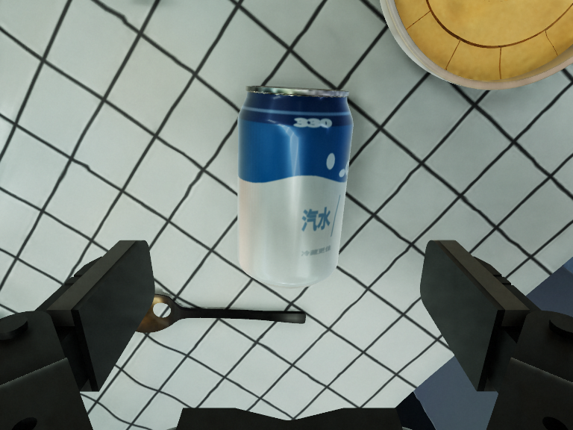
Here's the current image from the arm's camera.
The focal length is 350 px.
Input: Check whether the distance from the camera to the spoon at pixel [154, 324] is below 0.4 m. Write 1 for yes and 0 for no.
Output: 1
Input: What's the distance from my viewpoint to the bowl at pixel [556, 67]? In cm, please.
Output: About 16.2 cm from the camera.
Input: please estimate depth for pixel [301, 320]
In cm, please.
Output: Depth: 27.4 cm.
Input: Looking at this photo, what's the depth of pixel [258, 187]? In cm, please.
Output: Around 17.9 cm.
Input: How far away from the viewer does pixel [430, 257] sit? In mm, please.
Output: Roughly 104 mm.
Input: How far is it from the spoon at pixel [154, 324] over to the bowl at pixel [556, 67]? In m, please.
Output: I get 0.297 m.
